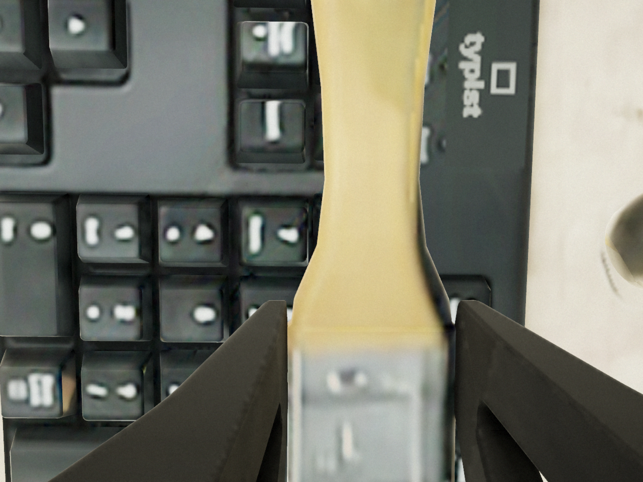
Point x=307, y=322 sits 8 centimetres from the camera.
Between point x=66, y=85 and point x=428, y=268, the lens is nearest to point x=428, y=268.
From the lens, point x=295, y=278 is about 13 centimetres away.
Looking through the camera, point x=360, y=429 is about 8 centimetres away.
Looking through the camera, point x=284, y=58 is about 12 centimetres away.
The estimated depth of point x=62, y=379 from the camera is 13 centimetres.
